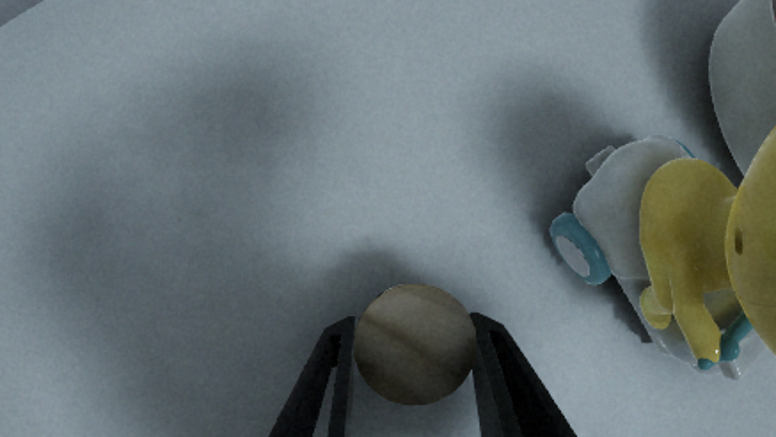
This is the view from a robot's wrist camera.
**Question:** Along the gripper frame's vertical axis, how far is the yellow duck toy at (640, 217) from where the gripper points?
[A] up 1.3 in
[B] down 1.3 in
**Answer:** A

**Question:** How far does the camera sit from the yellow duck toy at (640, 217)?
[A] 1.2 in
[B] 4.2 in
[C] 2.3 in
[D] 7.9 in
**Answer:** B

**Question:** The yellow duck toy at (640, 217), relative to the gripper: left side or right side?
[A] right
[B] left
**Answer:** A

